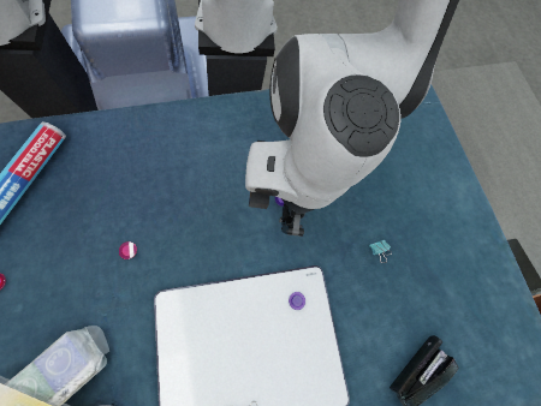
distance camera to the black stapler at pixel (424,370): 57 centimetres
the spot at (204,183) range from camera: 61 centimetres
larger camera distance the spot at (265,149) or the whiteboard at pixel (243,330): The whiteboard at pixel (243,330)
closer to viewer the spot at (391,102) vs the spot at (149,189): The spot at (391,102)
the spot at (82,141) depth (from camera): 60 centimetres
